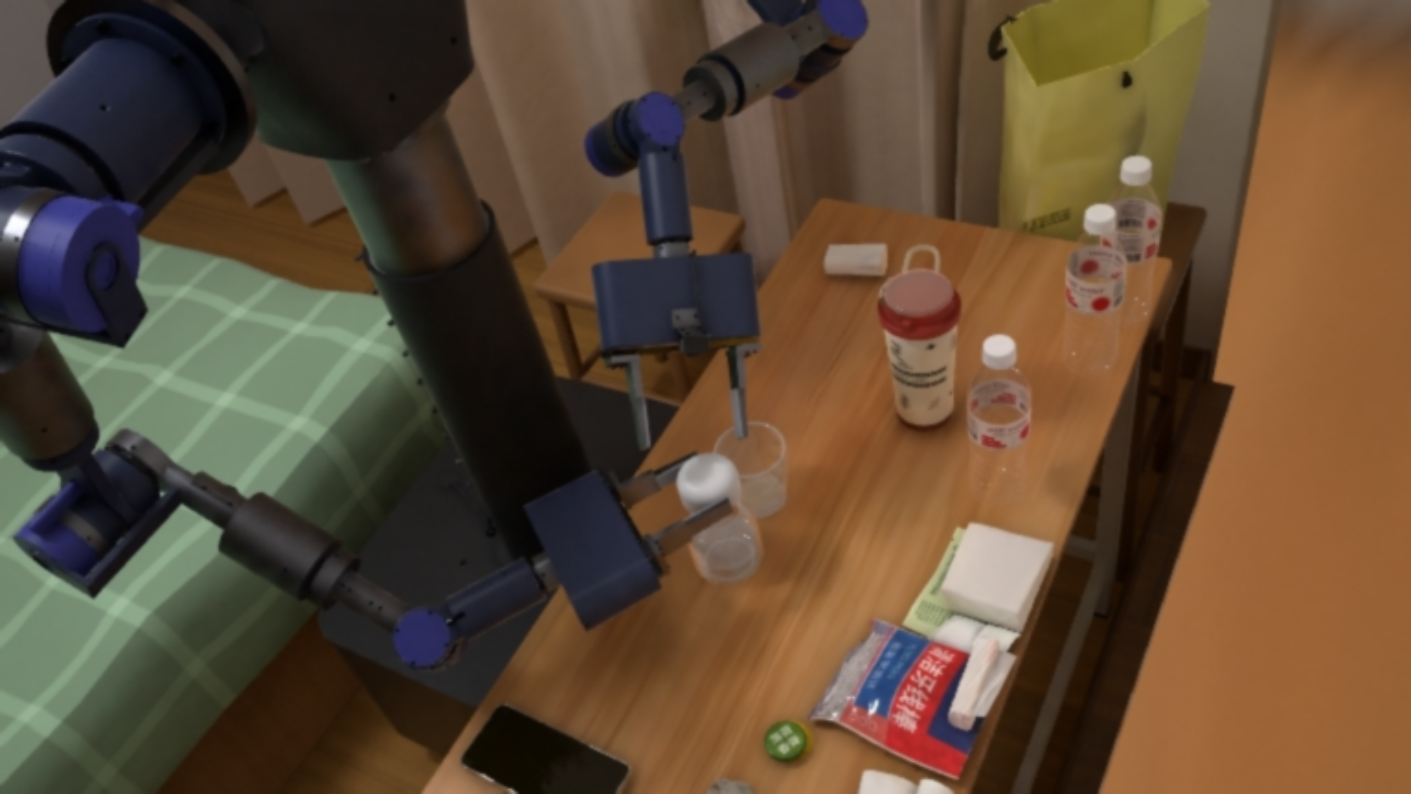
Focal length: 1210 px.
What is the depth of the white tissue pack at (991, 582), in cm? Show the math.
Real size ≈ 9.5 cm
Edges: (979, 619), (1008, 532)
Size in pixels = √((1008 − 979)² + (619 − 532)²) = 92 px
Depth = focal length × real size / size in pixels = 1210 × 9.5 / 92 = 124.9 cm
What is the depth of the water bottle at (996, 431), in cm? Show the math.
Real size ≈ 6.0 cm
Edges: (968, 431), (1030, 431)
Size in pixels = 1030 − 968 = 62 px
Depth = focal length × real size / size in pixels = 1210 × 6.0 / 62 = 117.1 cm
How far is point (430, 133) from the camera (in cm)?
126.0
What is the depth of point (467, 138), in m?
2.694
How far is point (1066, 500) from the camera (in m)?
1.277
